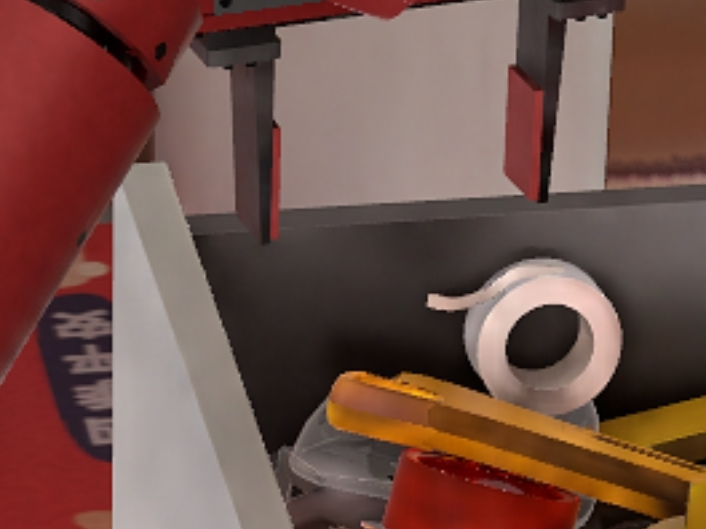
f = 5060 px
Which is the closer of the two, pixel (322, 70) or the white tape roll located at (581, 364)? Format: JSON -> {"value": "white tape roll located at (581, 364)"}
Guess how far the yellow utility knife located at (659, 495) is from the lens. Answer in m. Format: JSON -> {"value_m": 1.8}
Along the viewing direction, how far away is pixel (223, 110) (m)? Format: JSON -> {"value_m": 3.7}
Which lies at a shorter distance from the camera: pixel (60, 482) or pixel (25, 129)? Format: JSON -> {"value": "pixel (25, 129)"}
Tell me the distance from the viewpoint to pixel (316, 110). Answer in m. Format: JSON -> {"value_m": 3.3}
